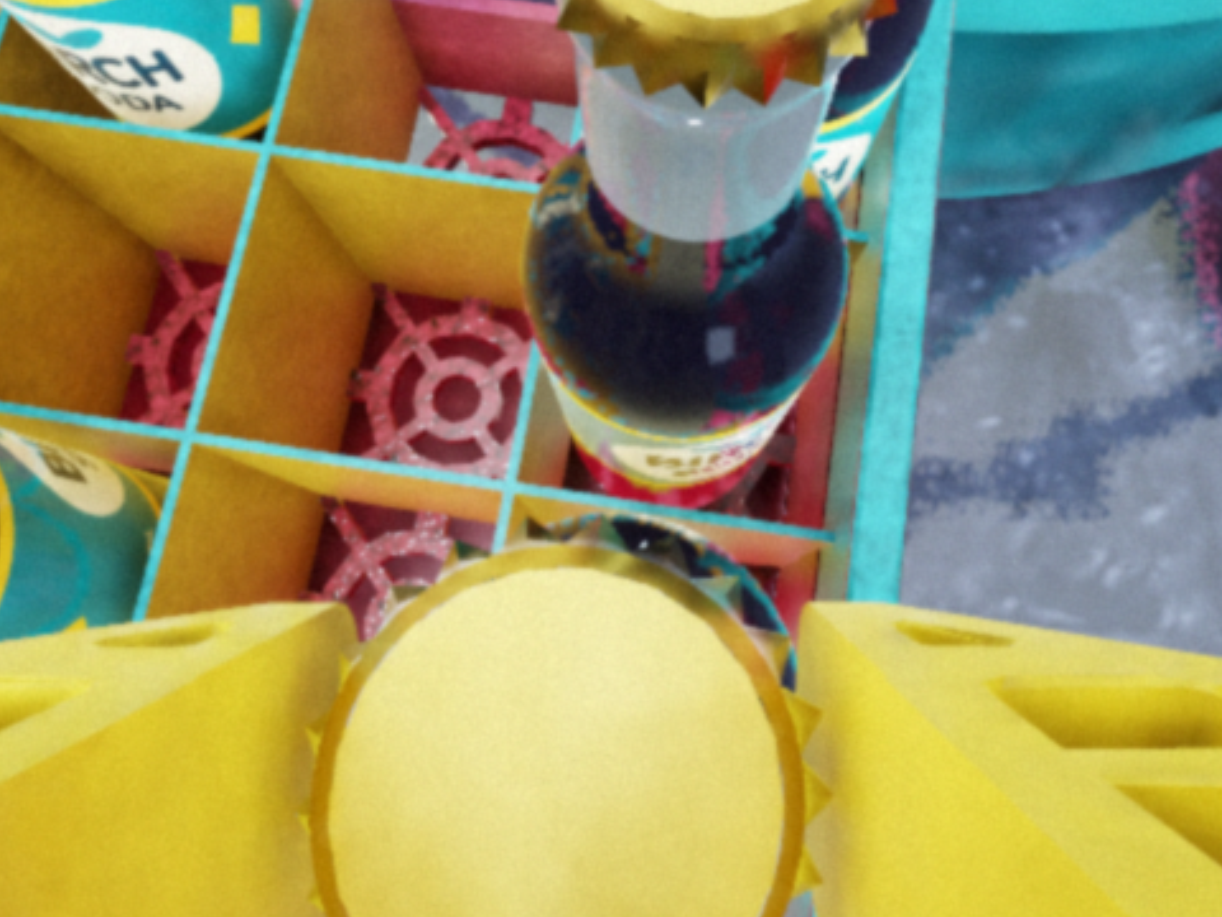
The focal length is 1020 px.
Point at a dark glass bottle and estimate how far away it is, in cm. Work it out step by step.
Location: (658, 747)
Opposite edges: (303, 826), (819, 778)
Span in pixels = sqrt((819 - 303)^2 + (826 - 778)^2) = 518 px
True span ≈ 2.7 cm
Depth = focal length * true span / span in pixels = 1020 * 2.7 / 518 = 5.3 cm
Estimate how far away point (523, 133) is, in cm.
30.5
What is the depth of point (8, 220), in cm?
23.1
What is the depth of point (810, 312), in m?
0.14
